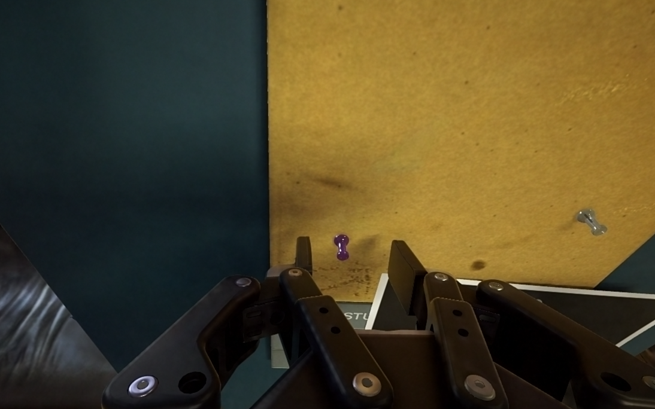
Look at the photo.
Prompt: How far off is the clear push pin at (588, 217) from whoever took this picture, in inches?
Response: 7.0

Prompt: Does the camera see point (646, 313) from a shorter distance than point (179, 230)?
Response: no

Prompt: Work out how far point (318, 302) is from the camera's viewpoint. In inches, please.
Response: 3.8

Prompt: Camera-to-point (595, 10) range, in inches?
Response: 4.6

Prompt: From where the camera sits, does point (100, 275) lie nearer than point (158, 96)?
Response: no

